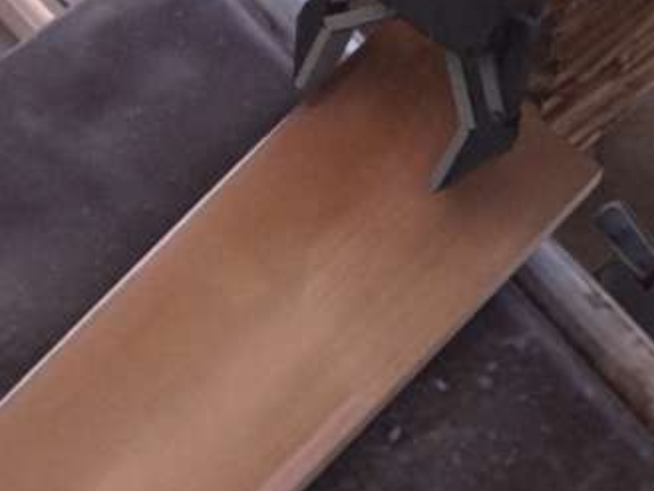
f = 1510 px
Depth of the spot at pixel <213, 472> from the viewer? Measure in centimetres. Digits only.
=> 76.4
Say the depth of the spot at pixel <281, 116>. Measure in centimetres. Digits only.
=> 84.5
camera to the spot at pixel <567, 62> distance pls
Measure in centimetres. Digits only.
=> 123.5
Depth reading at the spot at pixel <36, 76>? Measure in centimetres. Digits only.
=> 85.3
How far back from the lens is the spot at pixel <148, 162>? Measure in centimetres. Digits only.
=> 83.7
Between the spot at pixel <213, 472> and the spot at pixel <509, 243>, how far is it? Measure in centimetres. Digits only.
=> 19.6
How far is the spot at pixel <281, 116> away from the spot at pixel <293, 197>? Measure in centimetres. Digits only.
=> 6.0
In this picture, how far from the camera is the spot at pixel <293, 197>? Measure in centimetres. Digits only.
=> 80.9
